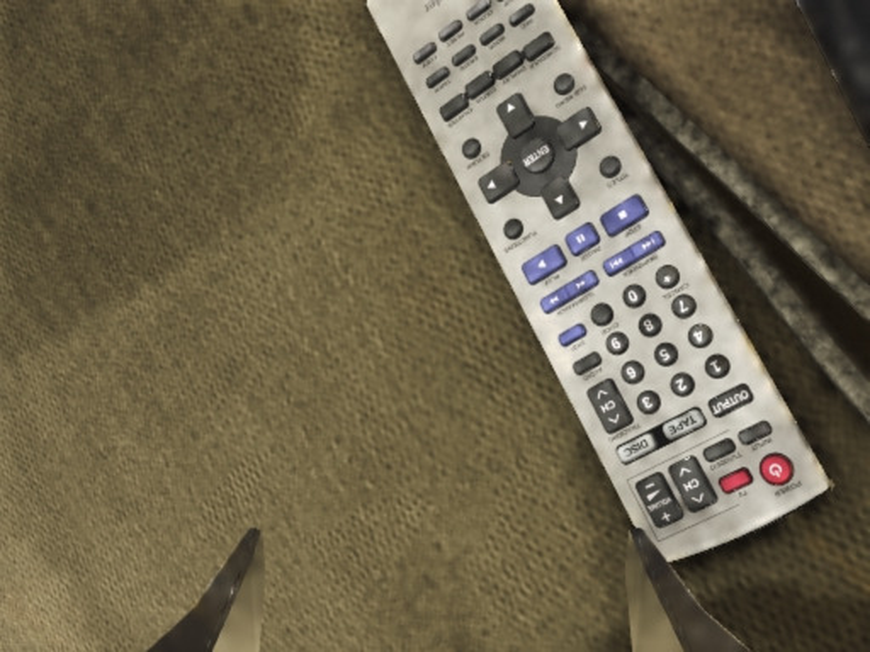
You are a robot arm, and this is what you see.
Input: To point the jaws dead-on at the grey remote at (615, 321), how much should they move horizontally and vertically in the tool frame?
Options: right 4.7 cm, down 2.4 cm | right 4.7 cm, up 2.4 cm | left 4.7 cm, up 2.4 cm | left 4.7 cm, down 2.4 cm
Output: right 4.7 cm, up 2.4 cm
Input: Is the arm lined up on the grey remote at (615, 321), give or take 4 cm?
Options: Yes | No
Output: No
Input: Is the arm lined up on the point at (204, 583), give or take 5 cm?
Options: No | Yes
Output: No
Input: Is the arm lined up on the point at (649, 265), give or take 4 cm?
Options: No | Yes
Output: No
